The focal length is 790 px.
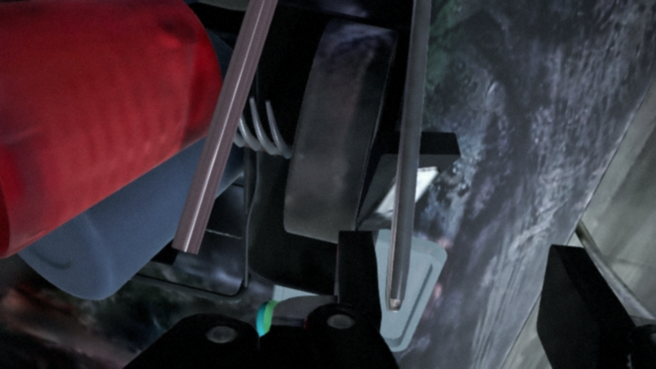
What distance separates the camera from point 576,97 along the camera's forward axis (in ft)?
1.52

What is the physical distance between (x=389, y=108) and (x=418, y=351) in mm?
414

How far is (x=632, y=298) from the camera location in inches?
58.83

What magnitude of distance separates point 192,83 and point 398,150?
0.07m

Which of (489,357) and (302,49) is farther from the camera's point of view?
(489,357)

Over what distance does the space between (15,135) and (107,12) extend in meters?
0.06

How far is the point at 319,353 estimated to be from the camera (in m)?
0.12

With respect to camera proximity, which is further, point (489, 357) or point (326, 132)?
point (489, 357)

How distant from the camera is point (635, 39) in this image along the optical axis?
16.81 inches

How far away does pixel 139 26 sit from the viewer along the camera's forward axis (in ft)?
0.82

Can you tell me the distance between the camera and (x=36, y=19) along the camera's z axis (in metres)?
0.23

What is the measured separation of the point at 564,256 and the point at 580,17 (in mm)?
297

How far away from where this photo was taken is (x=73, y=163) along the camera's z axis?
9.09 inches

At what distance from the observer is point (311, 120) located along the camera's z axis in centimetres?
23.9

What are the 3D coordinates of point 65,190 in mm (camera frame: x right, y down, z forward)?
(-78, 2, 233)

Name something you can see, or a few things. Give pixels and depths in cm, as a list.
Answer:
- straw (195, 208): 25.6 cm
- metal utensil (403, 243): 21.7 cm
- black dish rack (232, 300): 39.4 cm
- fork (279, 143): 28.6 cm

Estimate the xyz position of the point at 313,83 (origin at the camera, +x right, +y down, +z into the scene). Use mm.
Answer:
(-4, -31, 240)

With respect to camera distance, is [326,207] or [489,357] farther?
[489,357]
